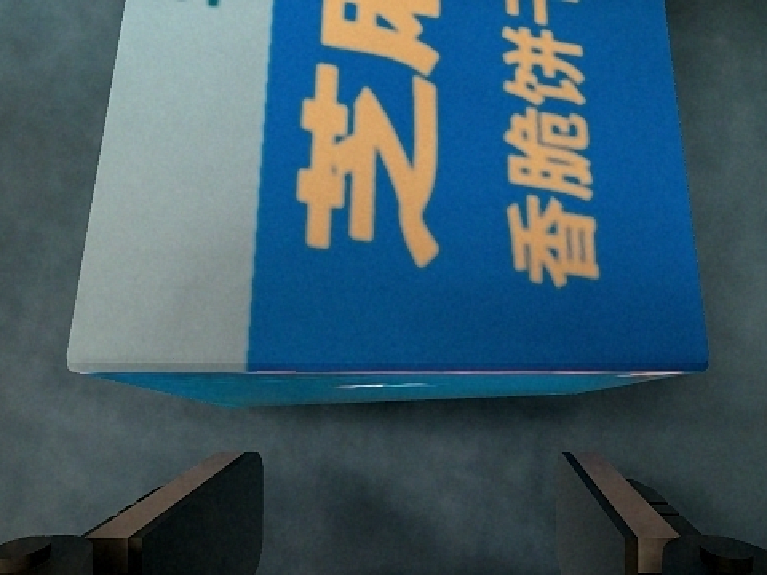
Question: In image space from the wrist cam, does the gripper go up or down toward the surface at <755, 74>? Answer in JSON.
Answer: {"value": "up"}

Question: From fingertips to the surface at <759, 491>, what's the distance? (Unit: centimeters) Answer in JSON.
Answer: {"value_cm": 8.4}

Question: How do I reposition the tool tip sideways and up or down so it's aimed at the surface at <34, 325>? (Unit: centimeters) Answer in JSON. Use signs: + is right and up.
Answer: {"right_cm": -9.3, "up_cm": 3.2}

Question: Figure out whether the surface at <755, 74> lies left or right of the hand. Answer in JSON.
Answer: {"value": "right"}

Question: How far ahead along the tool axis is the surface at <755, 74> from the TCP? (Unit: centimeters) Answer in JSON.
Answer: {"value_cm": 4.7}

